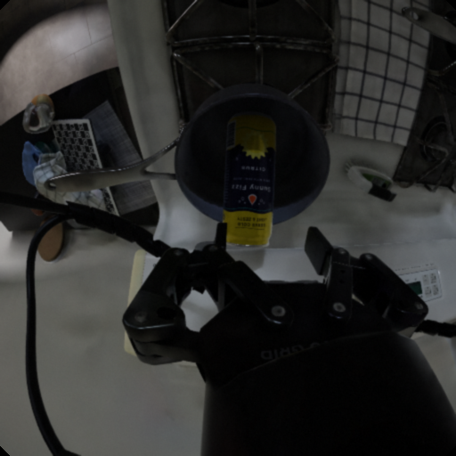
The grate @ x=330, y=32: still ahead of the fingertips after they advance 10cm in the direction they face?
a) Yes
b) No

b

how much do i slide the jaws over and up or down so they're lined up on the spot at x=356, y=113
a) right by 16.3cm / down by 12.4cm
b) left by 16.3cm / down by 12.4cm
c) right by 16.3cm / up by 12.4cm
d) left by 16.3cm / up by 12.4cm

c

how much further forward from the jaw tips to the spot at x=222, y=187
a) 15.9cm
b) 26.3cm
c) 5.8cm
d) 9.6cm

a

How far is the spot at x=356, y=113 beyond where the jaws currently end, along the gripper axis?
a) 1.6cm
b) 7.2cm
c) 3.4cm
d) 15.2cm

d

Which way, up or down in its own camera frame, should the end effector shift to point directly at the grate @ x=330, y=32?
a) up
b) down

a

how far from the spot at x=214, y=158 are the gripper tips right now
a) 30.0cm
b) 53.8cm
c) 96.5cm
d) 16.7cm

d

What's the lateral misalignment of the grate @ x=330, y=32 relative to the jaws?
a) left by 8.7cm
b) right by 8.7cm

b

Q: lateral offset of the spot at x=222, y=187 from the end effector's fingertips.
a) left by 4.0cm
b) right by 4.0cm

a

